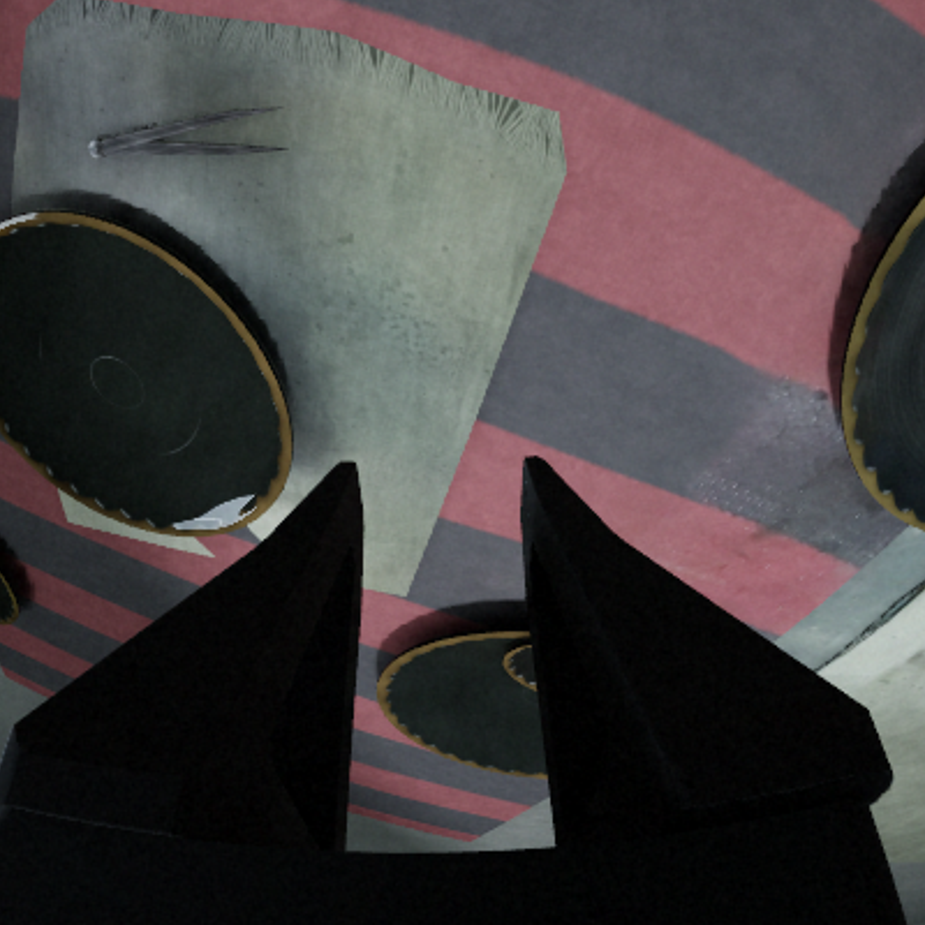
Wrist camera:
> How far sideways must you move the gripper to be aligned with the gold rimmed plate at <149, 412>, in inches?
8.9 left
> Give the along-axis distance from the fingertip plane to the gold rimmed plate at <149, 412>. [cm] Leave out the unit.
31.6
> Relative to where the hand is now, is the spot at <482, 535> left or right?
right
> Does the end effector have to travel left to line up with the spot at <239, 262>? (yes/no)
yes
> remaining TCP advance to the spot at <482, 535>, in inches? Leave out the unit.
11.4
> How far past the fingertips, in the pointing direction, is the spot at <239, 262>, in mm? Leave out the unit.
295
